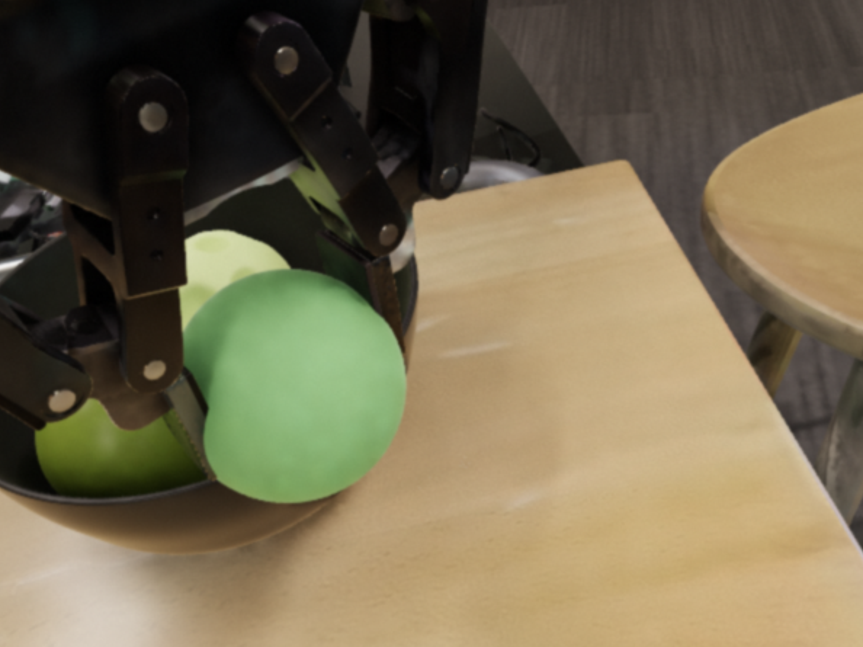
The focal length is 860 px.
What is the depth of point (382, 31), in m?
0.199
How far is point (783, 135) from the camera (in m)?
0.633
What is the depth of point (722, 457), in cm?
31.1
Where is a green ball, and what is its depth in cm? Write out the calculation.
Location: (320, 374)
Edges: (270, 270), (326, 497)
Size in the image = √((326 - 270)² + (497 - 270)²) = 234 px
True size ≈ 5.8 cm
Distance = focal length · true size / size in the image = 860 · 5.8 / 234 = 21.3 cm
